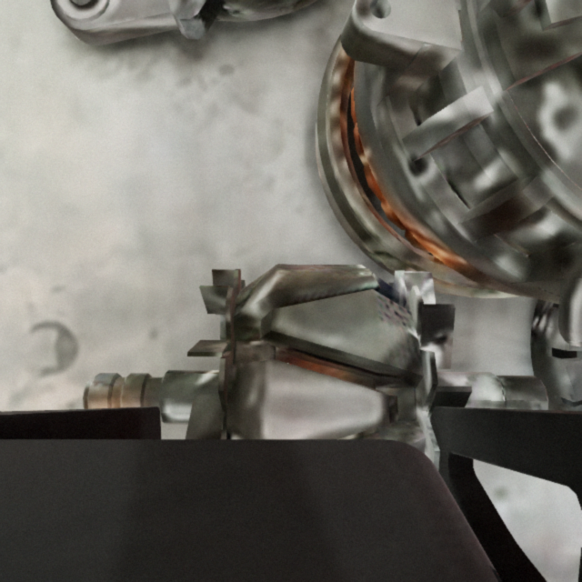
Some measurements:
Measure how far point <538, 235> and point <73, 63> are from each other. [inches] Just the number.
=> 7.4
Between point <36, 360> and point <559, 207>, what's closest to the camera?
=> point <559, 207>
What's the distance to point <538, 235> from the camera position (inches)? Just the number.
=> 4.5
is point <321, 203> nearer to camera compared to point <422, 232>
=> no
